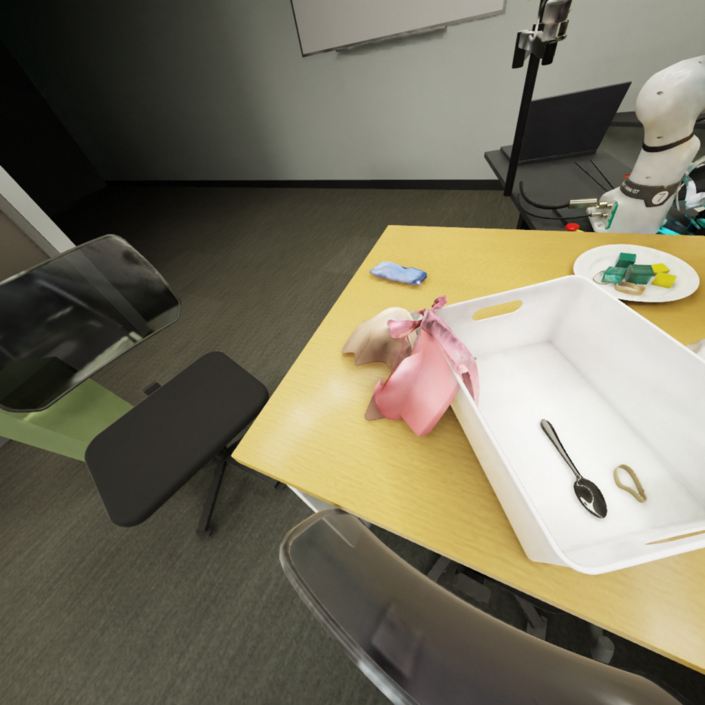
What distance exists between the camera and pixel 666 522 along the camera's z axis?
39.2cm

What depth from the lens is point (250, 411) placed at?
105.8 cm

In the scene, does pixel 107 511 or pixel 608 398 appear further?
pixel 107 511

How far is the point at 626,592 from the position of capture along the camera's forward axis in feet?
1.171

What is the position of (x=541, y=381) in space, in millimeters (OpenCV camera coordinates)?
(360, 54, 559)

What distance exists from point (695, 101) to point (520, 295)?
0.650 metres

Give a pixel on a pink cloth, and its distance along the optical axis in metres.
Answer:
[419,402], 0.489 metres

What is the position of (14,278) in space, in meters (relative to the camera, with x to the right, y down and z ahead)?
(-1.056, -0.231, 0.917)

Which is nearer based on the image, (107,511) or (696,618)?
(696,618)

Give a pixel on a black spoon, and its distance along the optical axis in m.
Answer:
(581,486), 0.425 m

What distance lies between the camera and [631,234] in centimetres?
80.3

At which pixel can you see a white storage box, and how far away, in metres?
[551, 361], 0.584 metres

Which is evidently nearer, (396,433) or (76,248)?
(396,433)

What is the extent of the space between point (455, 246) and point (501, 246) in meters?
0.130

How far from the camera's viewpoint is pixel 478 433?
1.349 ft

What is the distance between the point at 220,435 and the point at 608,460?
1.021m

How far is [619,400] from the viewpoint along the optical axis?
0.486 metres

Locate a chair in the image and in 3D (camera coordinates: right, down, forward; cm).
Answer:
(61, 310), at (-97.5, -14.0, 98.6)

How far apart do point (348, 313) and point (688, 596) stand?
717 mm

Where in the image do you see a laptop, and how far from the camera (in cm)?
(566, 126), 128.3 cm

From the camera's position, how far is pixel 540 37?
0.598 meters

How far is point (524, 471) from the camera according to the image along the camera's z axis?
46.1 centimetres
